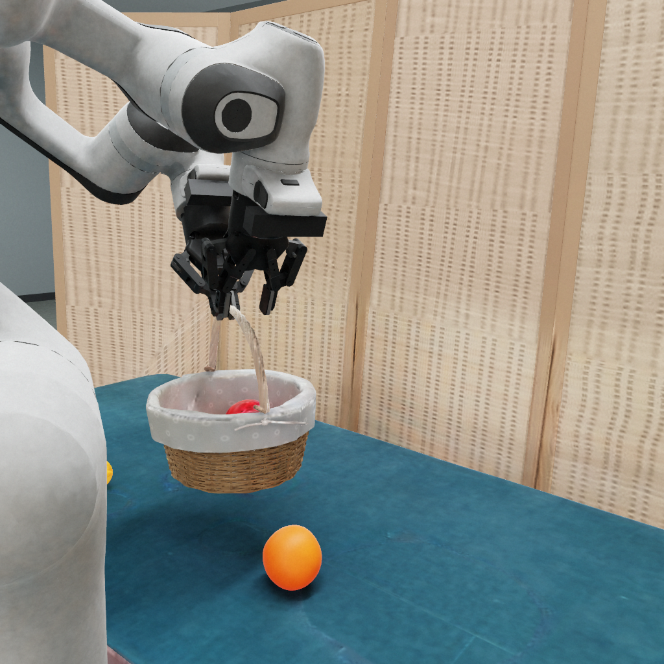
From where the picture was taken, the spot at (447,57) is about 51.9 inches away.
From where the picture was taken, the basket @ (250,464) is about 31.3 inches away.
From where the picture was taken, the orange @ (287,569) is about 29.9 inches away.
